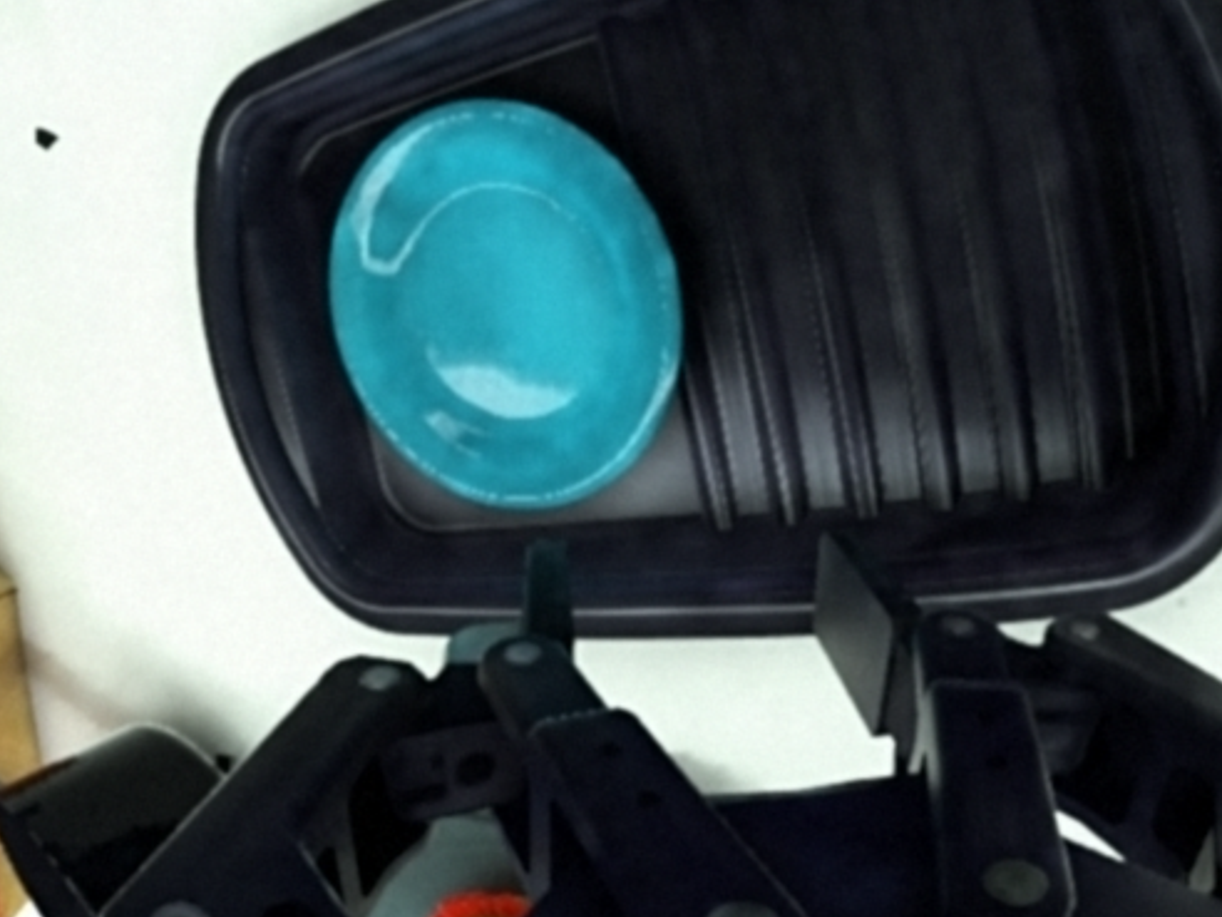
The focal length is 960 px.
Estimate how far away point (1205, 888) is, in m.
0.07
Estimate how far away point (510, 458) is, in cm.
23.5
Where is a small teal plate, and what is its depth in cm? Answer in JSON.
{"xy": [463, 247], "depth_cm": 23.6}
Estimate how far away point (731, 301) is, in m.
0.21
